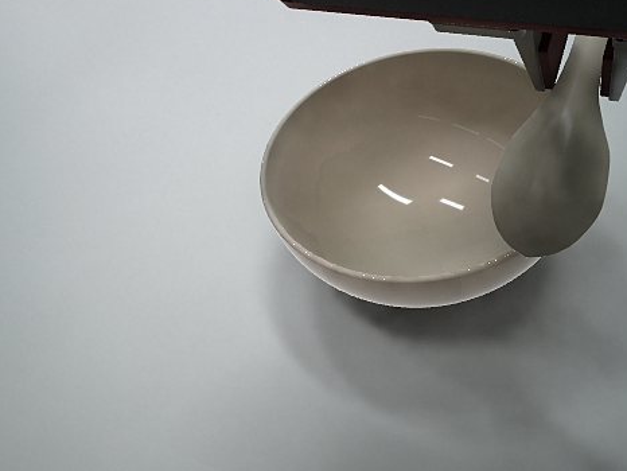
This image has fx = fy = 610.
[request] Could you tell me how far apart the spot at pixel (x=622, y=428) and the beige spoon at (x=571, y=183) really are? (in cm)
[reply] 11.7
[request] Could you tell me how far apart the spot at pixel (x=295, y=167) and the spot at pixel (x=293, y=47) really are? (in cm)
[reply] 17.7
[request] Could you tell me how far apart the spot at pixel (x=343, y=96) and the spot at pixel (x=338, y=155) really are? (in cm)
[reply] 3.4
